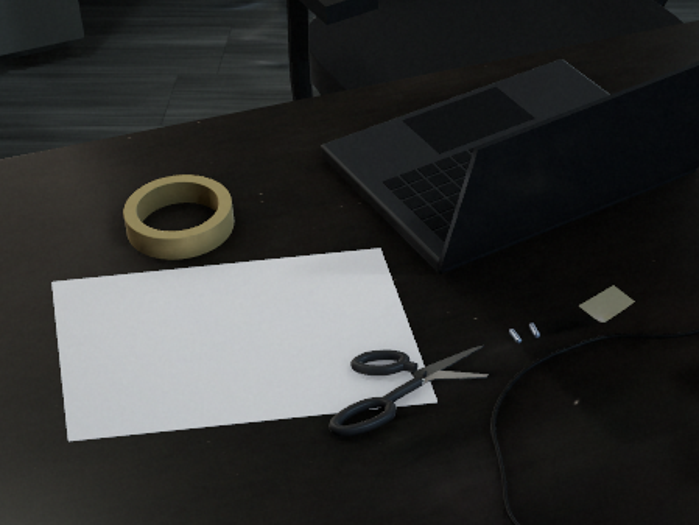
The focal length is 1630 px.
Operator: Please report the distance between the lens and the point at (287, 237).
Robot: 1.49 metres
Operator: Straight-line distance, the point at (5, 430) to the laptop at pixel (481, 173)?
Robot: 0.43 metres
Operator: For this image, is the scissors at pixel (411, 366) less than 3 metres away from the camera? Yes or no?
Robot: yes
